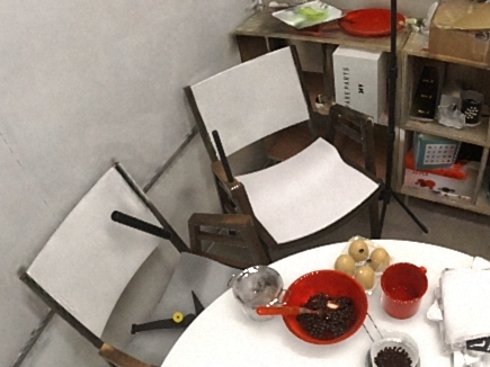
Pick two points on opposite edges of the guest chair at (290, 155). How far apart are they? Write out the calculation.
True size ≈ 56.9 cm
Edges: (214, 180), (372, 129)
Apparent size = √((372 - 214)² + (180 - 129)²) = 166 px
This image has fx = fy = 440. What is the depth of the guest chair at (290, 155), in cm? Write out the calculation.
Depth = focal length · true size / apparent size = 440 · 56.9 / 166 = 150.8 cm
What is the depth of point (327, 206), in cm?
148.6
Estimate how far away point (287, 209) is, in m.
1.506
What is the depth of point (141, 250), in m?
1.309
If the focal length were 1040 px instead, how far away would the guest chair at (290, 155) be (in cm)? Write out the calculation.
Depth = focal length · true size / apparent size = 1040 · 56.9 / 166 = 356.5 cm
